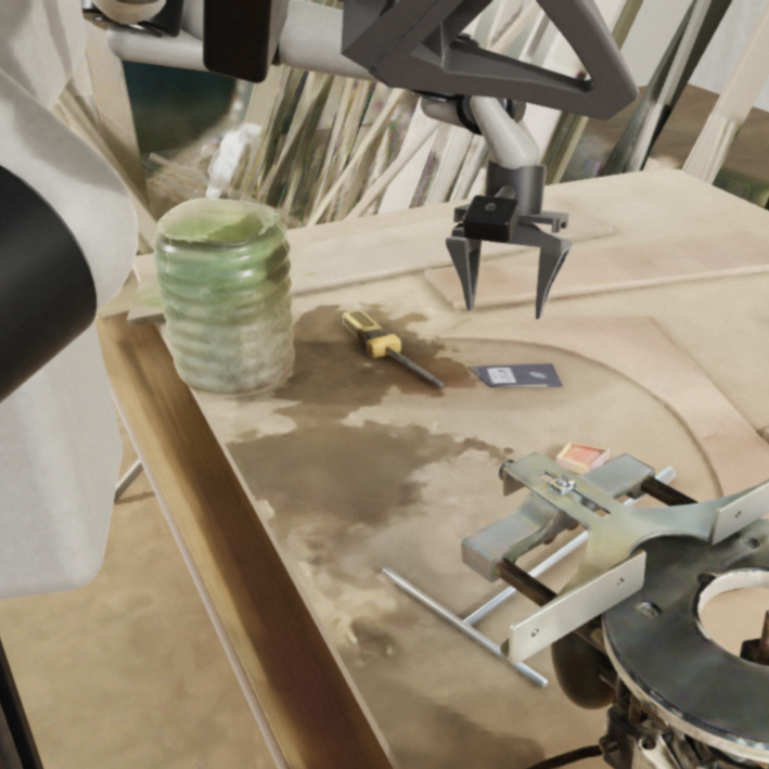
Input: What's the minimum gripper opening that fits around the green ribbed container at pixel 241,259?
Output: 0.14 metres.
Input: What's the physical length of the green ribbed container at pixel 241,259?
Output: 0.23 metres.
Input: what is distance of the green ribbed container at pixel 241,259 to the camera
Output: 1.09 metres.
